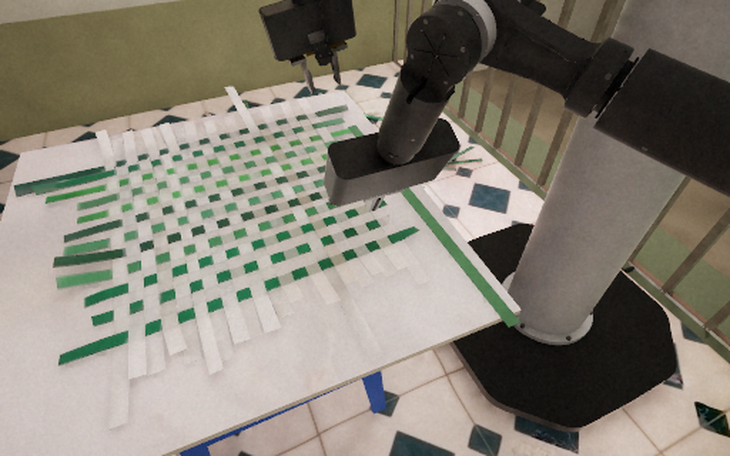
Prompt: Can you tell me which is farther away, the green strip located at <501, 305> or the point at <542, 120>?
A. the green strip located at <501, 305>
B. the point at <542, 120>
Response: B. the point at <542, 120>

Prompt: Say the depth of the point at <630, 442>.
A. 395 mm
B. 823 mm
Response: B. 823 mm

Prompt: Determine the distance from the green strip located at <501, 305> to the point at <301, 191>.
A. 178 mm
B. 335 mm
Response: B. 335 mm

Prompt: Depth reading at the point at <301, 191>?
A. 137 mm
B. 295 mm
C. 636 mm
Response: C. 636 mm

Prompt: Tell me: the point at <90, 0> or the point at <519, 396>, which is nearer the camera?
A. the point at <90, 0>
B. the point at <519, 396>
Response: B. the point at <519, 396>

